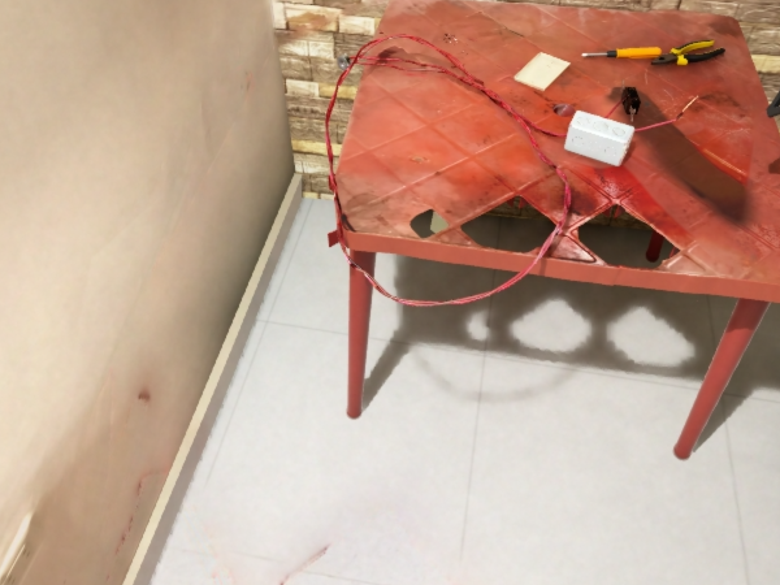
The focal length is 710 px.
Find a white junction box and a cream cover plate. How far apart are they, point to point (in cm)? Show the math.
White junction box: pixel (583, 125), depth ≈ 125.5 cm
Cream cover plate: pixel (538, 73), depth ≈ 146.4 cm
Offset across the image ≈ 14.4 cm
Depth offset = 146.4 − 125.5 = 20.9 cm
Distance = √(offset across the image² + depth offset²) = √(14.4² + 20.9²) = 25.4 cm
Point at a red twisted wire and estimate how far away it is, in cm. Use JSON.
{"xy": [349, 63], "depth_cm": 148.0}
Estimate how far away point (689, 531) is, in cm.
155.8
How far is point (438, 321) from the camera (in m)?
1.94
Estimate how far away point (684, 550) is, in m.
1.53
